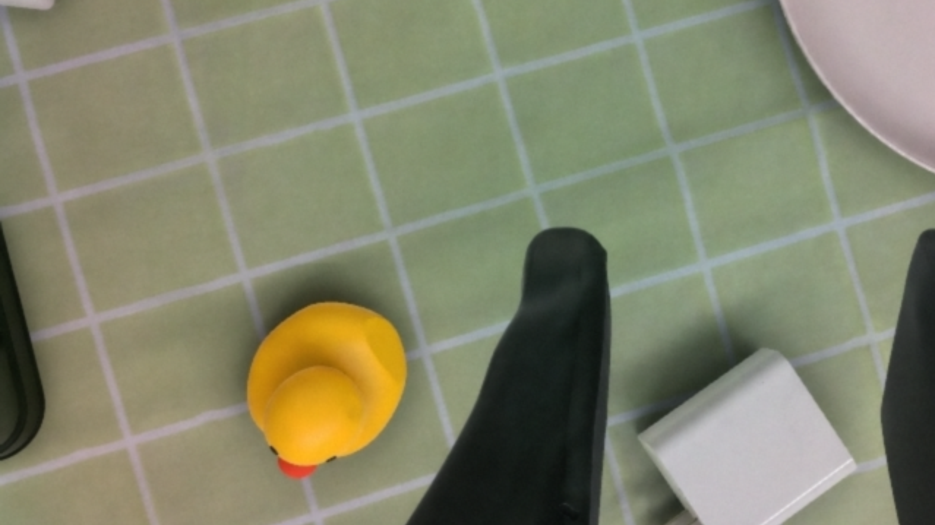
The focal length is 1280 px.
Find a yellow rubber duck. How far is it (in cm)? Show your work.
Pixel: (306, 376)
Edges: (254, 420), (400, 341)
Apparent size = sqrt((400 - 254)**2 + (420 - 341)**2) = 166 px
True size ~ 5.0 cm
Depth = focal length * true size / apparent size = 1280 * 5.0 / 166 = 38.6 cm
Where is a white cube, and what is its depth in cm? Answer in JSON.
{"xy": [771, 464], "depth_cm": 39.3}
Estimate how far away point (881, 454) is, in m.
0.427
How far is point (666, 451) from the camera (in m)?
0.390
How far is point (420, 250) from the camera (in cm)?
41.0
